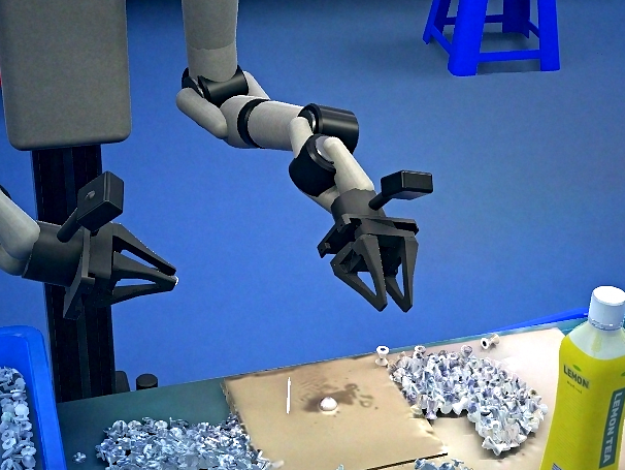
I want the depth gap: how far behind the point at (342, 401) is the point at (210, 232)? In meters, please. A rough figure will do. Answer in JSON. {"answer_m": 1.9}
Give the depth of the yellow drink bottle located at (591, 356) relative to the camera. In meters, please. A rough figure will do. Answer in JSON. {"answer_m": 1.1}
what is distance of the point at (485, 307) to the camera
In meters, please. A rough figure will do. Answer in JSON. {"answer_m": 2.9}
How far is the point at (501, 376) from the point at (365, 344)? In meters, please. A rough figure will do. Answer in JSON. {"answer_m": 1.4}
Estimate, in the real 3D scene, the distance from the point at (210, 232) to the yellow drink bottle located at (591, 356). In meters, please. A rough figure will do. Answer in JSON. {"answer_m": 2.1}
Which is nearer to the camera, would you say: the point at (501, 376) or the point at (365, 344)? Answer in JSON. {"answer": "point at (501, 376)"}
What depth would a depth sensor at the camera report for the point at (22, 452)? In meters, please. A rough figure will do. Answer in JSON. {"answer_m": 1.1}
